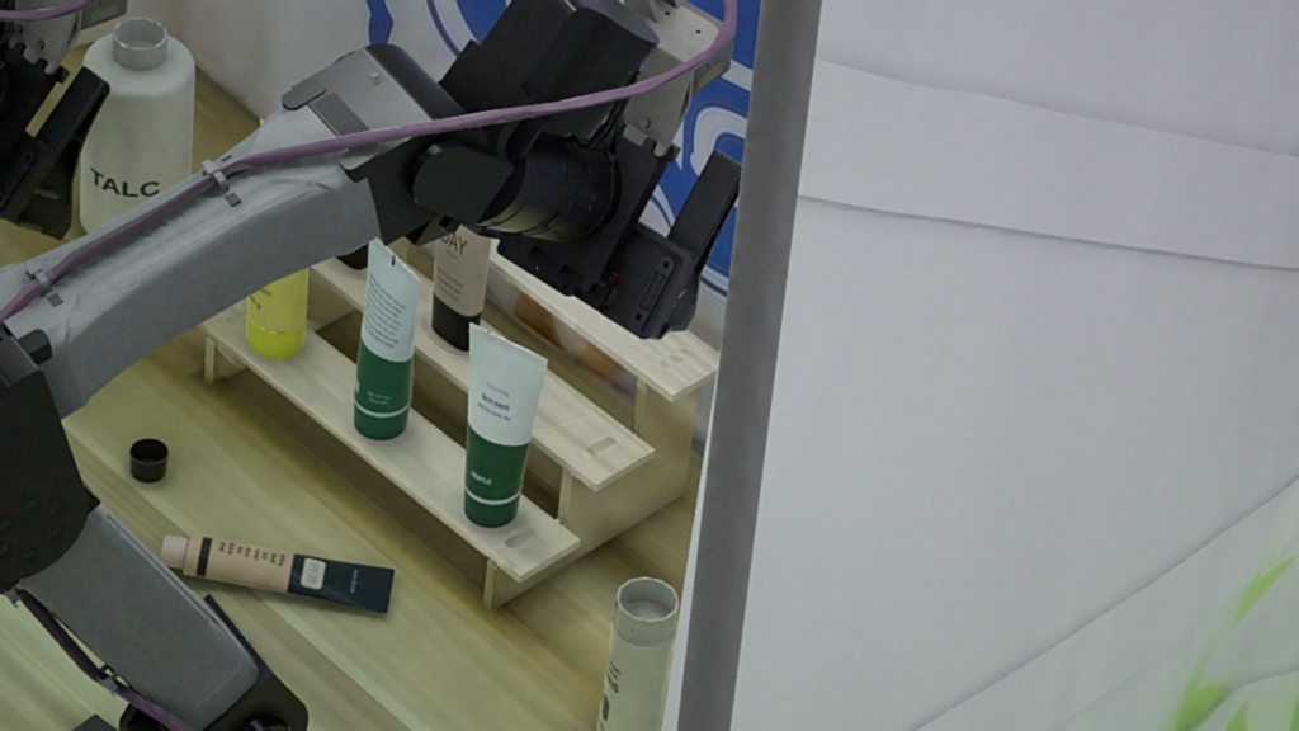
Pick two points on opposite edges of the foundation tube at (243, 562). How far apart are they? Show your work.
Physical span: about 13.4 cm
Opposite edges: (162, 546), (390, 591)
Span in pixels = sqrt((390 - 162)^2 + (591 - 546)^2) = 232 px
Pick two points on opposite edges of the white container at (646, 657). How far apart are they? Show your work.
Physical span: about 3.4 cm
Opposite edges: (609, 652), (669, 660)
Span in pixels = sqrt((669 - 609)^2 + (660 - 652)^2) = 61 px
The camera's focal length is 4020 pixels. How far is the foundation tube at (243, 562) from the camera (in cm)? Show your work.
Depth = focal length * physical span / span in pixels = 4020 * 13.4 / 232 = 232.2 cm
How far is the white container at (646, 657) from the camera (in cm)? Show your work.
Depth = focal length * physical span / span in pixels = 4020 * 3.4 / 61 = 224.1 cm
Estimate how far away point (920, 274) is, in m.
1.552
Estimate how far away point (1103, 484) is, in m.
1.767
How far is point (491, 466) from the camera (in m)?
2.294
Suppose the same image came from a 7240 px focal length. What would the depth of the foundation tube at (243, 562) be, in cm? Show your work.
Depth = focal length * physical span / span in pixels = 7240 * 13.4 / 232 = 418.2 cm
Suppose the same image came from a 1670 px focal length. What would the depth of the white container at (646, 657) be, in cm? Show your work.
Depth = focal length * physical span / span in pixels = 1670 * 3.4 / 61 = 93.1 cm
